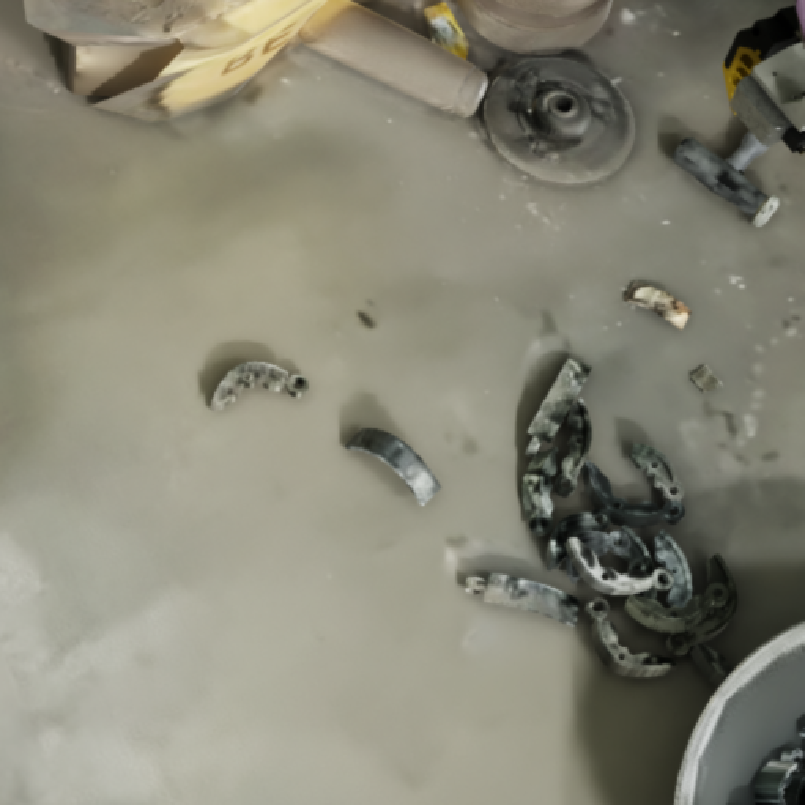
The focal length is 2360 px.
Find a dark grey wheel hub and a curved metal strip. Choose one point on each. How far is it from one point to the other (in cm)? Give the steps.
Dark grey wheel hub: at (542, 140), depth ≈ 191.3 cm
Curved metal strip: at (517, 597), depth ≈ 176.2 cm
Offset in the image plane ≈ 36.2 cm
Depth offset = 191.3 − 176.2 = 15.1 cm
Straight-line distance = √(offset in the image plane² + depth offset²) = √(36.2² + 15.1²) = 39.2 cm
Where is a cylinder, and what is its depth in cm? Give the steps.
Location: (396, 65)
Edge pixels: (381, 81), (407, 29)
Size in the image = √((407 − 381)² + (81 − 29)²) = 58 px
Actual size ≈ 4.7 cm
Distance = focal length × actual size / size in the image = 2360 × 4.7 / 58 = 191.2 cm
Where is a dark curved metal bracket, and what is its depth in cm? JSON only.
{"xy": [698, 652], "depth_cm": 175.7}
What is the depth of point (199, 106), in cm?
191.3
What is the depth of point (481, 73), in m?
1.908
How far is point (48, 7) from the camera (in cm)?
178.0
